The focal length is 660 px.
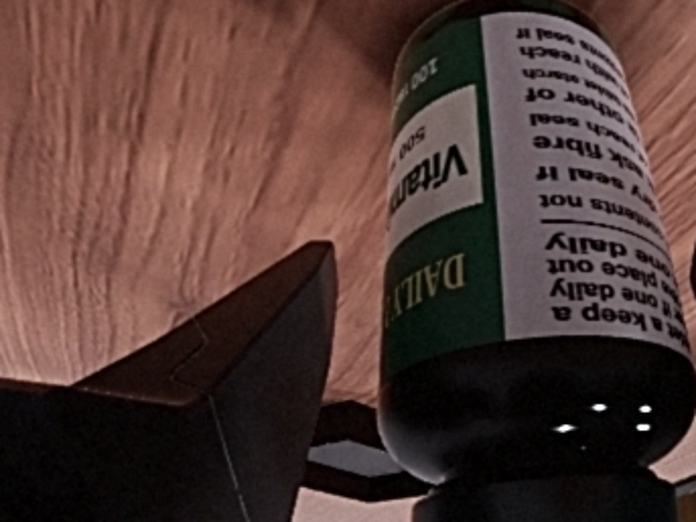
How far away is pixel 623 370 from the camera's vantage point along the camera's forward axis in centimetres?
7.5

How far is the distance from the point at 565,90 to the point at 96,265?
0.18 metres

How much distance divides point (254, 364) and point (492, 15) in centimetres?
7.6

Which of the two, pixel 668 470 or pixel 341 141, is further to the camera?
pixel 668 470

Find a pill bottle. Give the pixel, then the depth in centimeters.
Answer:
[536, 271], 8.2 centimeters

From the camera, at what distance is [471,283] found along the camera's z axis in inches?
3.35

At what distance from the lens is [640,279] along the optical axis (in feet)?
0.27

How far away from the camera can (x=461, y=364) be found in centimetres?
8.0

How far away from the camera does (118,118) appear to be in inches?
6.28

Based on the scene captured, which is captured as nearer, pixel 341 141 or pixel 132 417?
pixel 132 417

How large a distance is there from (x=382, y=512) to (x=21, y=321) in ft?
1.44

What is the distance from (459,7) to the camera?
11.5 centimetres

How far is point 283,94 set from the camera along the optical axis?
5.83 inches

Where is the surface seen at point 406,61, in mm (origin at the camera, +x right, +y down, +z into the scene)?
(11, -38, 122)

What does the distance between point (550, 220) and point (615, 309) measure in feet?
0.05

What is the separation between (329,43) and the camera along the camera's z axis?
5.27 inches

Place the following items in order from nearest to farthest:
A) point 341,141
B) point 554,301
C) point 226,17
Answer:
1. point 554,301
2. point 226,17
3. point 341,141

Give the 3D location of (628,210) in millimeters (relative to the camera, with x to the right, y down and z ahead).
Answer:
(40, -7, 89)
